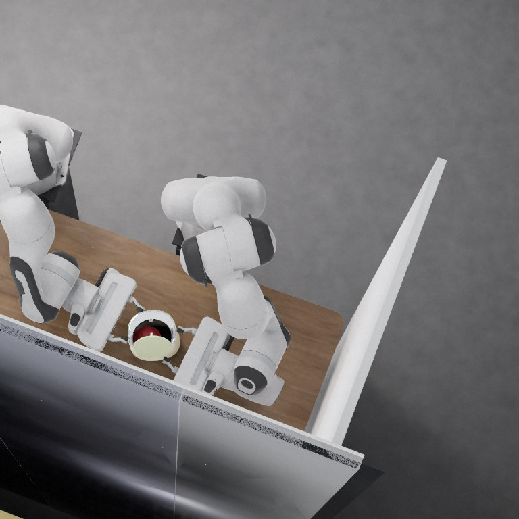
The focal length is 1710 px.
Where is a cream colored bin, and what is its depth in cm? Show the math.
Location: (157, 347)
Edge pixels: (153, 310), (153, 360)
Size in pixels = 360 − 310 = 50 px
True size ≈ 12.7 cm
Distance from the camera = focal length × true size / size in pixels = 1710 × 12.7 / 50 = 434.3 cm
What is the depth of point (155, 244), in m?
5.209
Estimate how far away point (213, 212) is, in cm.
391.1
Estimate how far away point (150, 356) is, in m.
4.194
